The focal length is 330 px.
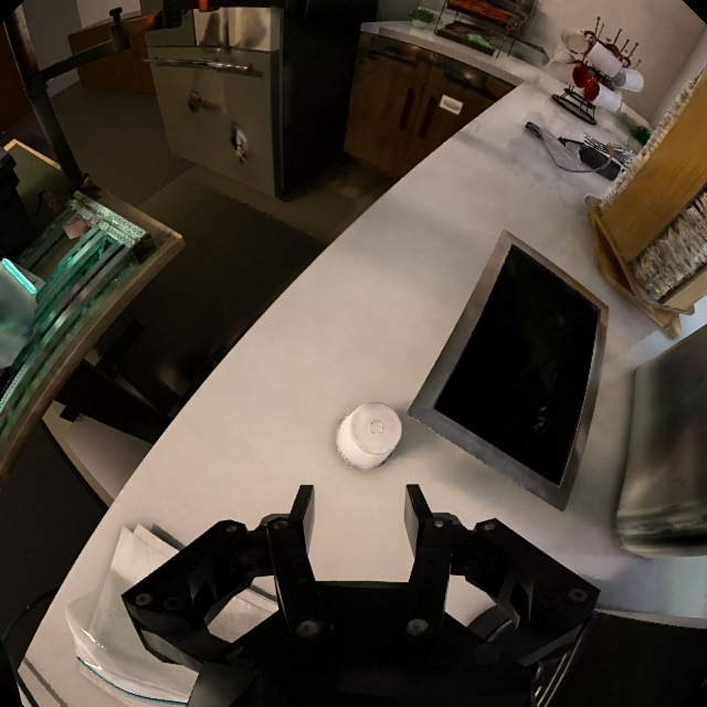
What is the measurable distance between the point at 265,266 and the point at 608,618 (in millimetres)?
1474

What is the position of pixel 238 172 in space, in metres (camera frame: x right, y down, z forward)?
(-0.587, -0.918, 1.450)

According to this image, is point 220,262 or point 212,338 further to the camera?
point 220,262

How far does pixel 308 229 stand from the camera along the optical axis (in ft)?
4.875

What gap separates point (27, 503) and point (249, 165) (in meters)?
1.812

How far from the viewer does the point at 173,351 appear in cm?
115.7

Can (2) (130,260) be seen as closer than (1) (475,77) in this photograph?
Yes

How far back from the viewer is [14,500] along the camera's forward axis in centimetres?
76.1

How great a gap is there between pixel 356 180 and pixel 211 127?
0.839m

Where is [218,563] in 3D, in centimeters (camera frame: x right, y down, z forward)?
(-5.2, 8.2, 10.4)

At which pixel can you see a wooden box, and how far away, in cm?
(632, 209), 33.2 cm

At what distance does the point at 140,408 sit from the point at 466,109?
5.338ft

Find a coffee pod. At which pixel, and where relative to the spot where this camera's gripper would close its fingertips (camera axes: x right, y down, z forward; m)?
[371, 443], offset (0.009, -0.017, 0.052)

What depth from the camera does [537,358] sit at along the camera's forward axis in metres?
0.537

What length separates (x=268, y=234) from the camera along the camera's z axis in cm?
144.5

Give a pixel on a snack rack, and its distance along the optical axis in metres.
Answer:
[470,35], 0.949 metres

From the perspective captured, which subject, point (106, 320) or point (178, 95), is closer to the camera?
point (106, 320)

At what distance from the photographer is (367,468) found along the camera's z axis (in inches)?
9.72

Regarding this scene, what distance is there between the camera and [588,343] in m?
0.348

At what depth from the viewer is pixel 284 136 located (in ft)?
3.986
